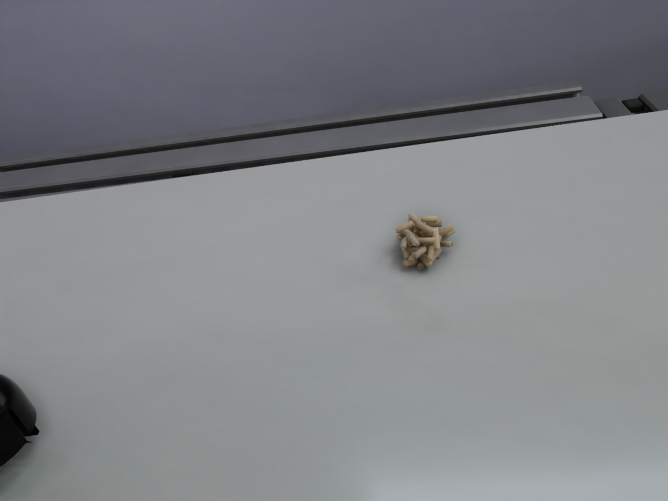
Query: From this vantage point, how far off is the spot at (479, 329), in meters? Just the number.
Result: 0.140
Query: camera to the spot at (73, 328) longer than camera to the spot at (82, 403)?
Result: Yep.
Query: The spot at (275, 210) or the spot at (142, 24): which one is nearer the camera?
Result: spot at (275, 210)
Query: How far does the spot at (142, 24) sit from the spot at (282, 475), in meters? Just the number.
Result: 0.249
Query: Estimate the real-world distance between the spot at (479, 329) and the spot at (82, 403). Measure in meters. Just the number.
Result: 0.096
